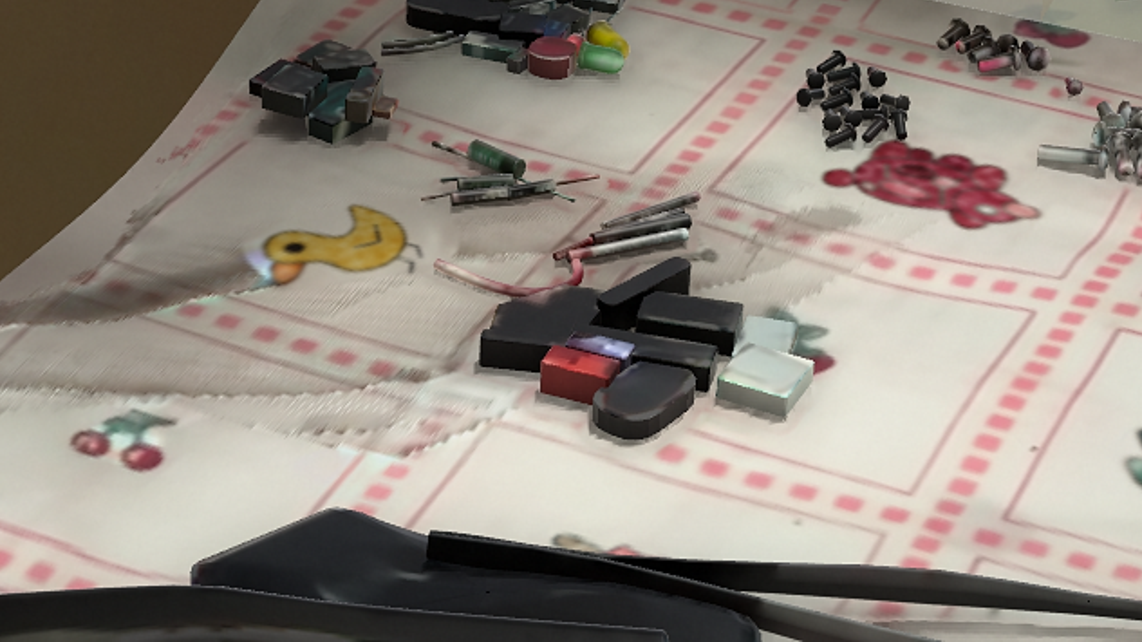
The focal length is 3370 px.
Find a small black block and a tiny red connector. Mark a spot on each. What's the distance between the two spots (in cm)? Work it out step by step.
Small black block: pixel (645, 348), depth ≈ 55.8 cm
Tiny red connector: pixel (597, 373), depth ≈ 54.9 cm
Gap in the image plane ≈ 0.9 cm
Depth gap = 55.8 - 54.9 = 0.9 cm
Total distance = √(gap in the image plane² + depth gap²) = √(0.9² + 0.9²) = 1.3 cm
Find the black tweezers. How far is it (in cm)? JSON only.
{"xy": [965, 590], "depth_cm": 50.2}
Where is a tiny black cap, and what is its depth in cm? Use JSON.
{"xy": [645, 391], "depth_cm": 54.9}
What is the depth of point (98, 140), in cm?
183.5
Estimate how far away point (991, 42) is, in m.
0.657
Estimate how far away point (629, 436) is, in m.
0.543
